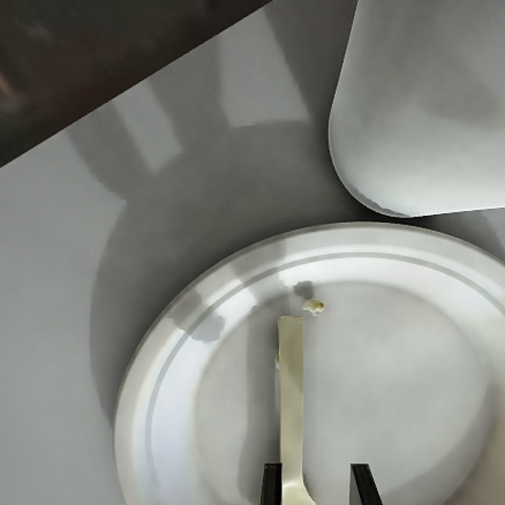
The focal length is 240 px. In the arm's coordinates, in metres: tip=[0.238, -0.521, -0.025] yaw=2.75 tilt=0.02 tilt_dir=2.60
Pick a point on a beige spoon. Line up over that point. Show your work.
Beige spoon: at (299, 500)
Spot straight below the gripper: (308, 429)
Error right in the image: about -0.005 m
Error up in the image: about -0.042 m
Image right, in the arm's axes = (cos(yaw), sin(yaw)) = (cos(2.75), sin(2.75)) = (-0.924, 0.382)
Image up, in the arm's axes = (-sin(yaw), cos(yaw)) = (-0.382, -0.924)
Move = error right * image right + error up * image up = -0.005 * (-0.924, 0.382) + (-0.042) * (-0.382, -0.924) = (0.021, 0.037) m
Goal = tip + move = (0.238, -0.521) + (0.021, 0.037) = (0.259, -0.484) m
Distance to move = sqrt(0.021^2 + 0.037^2) = 0.043 m
Lined up to begin with (within 0.02 m)? 0.043 >= 0.02, so no
